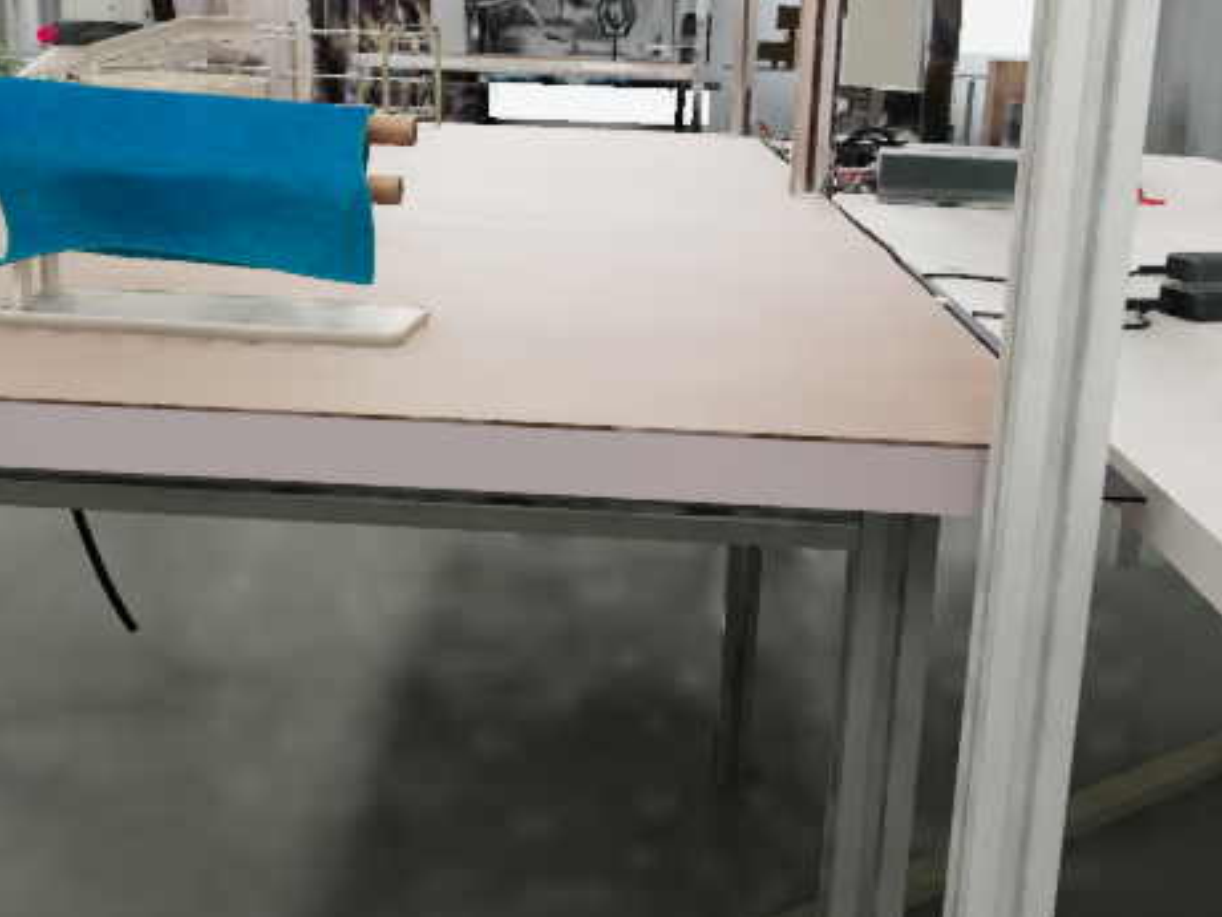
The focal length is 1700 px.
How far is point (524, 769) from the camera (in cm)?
211.3
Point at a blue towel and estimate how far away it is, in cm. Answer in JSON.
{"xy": [264, 190], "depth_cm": 94.3}
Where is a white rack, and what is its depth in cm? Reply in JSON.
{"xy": [81, 317], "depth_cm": 95.4}
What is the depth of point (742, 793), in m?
2.07
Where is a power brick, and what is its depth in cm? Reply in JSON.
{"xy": [1183, 299], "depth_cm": 115.1}
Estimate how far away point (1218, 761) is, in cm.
216.2
